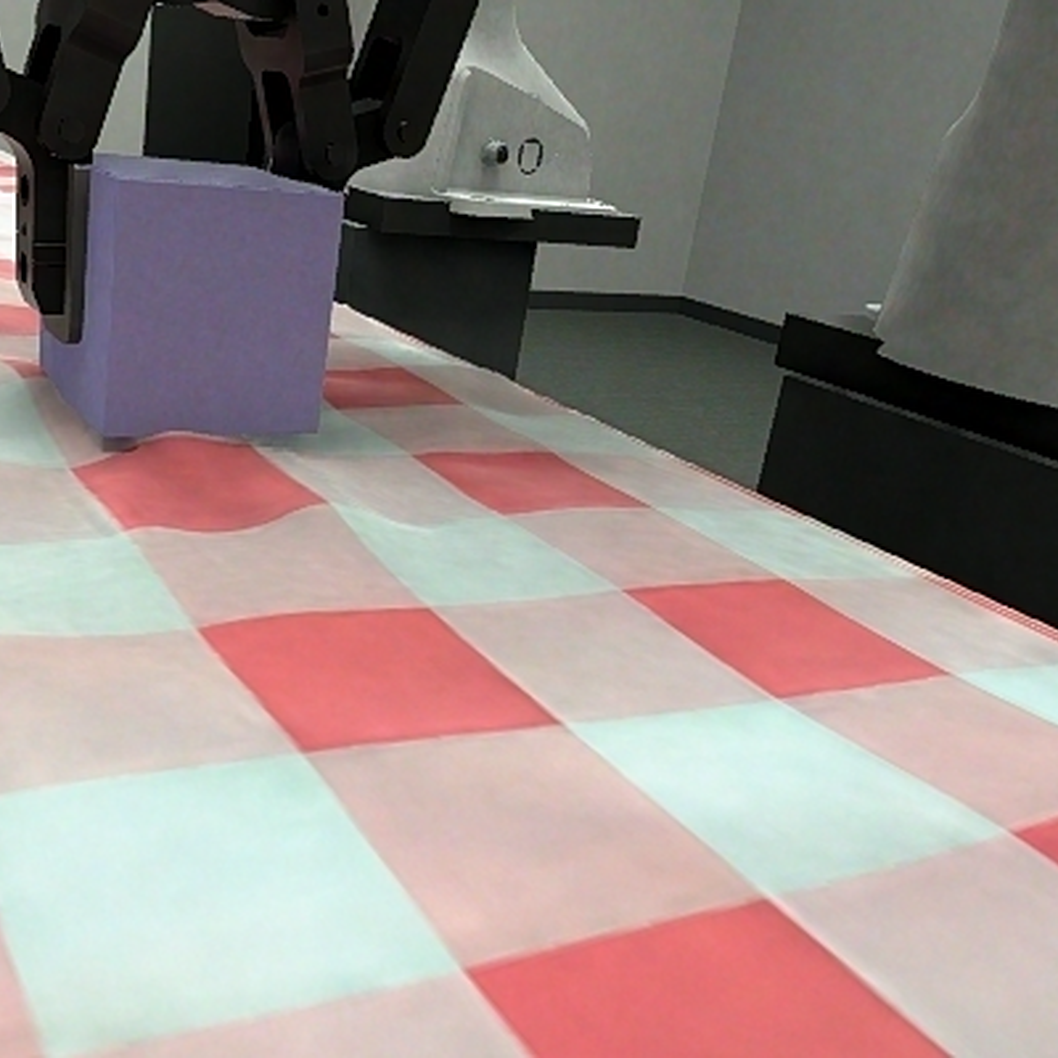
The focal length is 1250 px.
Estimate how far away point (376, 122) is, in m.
0.286
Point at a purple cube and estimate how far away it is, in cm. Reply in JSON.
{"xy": [194, 239], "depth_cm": 25.4}
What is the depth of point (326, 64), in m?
0.267
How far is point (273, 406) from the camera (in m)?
0.277
